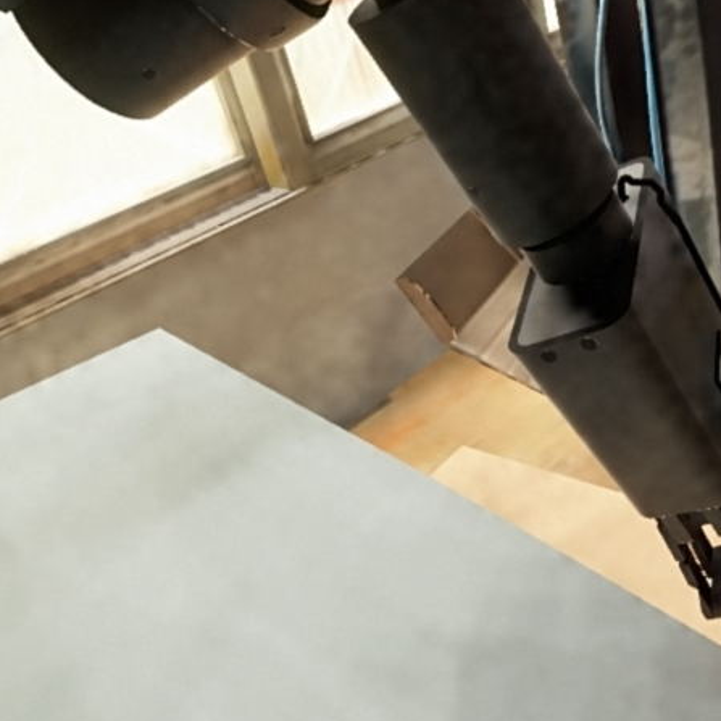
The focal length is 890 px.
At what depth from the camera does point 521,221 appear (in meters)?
0.275

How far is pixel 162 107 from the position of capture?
0.280 metres

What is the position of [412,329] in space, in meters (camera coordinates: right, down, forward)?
(0.067, -0.038, 1.098)

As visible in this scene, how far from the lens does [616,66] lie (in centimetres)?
99.2

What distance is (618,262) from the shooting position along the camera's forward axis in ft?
0.927

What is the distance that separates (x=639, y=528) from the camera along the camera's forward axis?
23.12 inches

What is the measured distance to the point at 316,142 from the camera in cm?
97.4

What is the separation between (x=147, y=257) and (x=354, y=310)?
0.793ft

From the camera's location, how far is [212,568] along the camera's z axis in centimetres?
29.4

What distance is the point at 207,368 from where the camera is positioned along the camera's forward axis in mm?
437

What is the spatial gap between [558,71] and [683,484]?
0.145m

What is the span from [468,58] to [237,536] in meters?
0.169

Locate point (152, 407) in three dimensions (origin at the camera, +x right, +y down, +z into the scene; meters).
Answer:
(-0.090, 0.021, 0.415)

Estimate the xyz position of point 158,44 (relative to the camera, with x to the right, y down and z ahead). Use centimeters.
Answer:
(-5.3, -8.5, 25.3)

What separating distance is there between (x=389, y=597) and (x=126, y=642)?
79mm

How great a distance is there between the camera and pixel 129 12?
0.247m

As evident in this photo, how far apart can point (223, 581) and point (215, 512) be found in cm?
4.1
